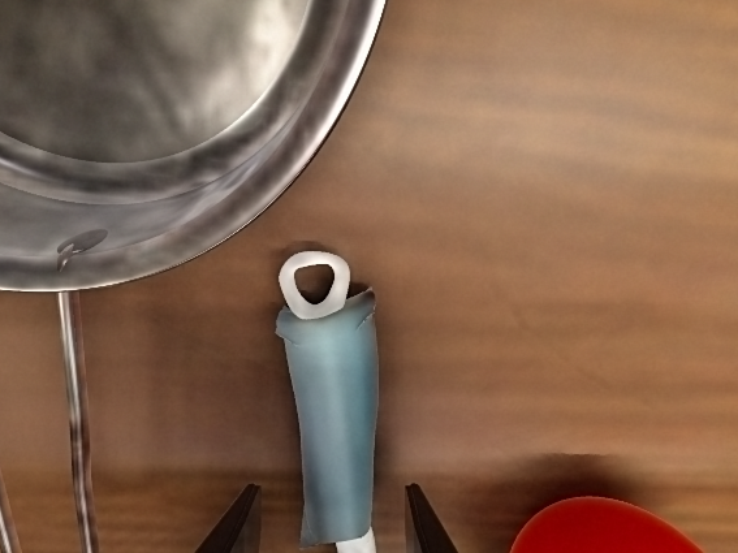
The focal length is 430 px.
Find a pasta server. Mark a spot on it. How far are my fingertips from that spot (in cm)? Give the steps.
Where the fingertips would meet: pixel (333, 511), depth ~ 9.2 cm
Pasta server: pixel (335, 430), depth ~ 8.6 cm
Ahead = object depth - fingertip depth = 8.6 - 9.2 = -0.6 cm
Right of the fingertips ~ 0.1 cm
Down from the fingertips ~ -2.0 cm
Distance = sqrt(ahead**2 + right**2 + down**2) = sqrt((-0.6)**2 + 0.1**2 + (-2.0)**2) = 2.1 cm
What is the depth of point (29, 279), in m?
0.06
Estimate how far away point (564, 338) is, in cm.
9.1
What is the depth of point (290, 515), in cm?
10.9
